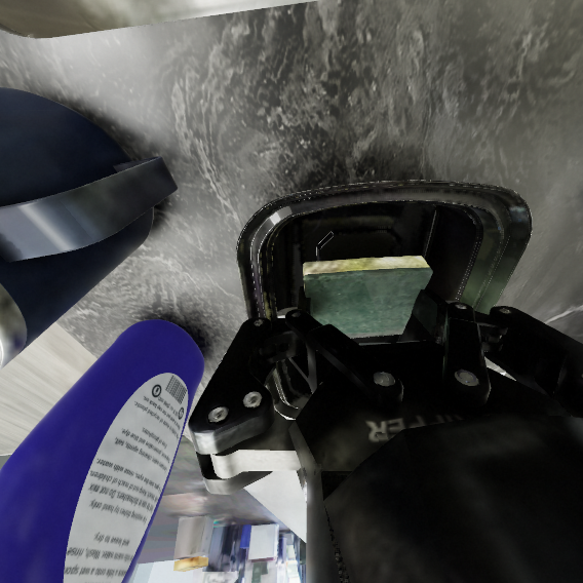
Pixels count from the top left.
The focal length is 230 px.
Q: For this image, determine the depth of the surface at x=207, y=457. Round it.
A: 3 in
Q: What's the straight distance from the blue dish soap bottle seen at x=96, y=470 over to the surface at x=437, y=243? Round it.
A: 10 in
Q: Need depth of the blue dish soap bottle seen at x=96, y=470 from the camera. Round it.
A: 6 in
Q: How much distance separates the camera from the surface at x=437, y=243? Round it.
A: 6 in
Q: distance camera the surface at x=48, y=151
Round it.
A: 4 in
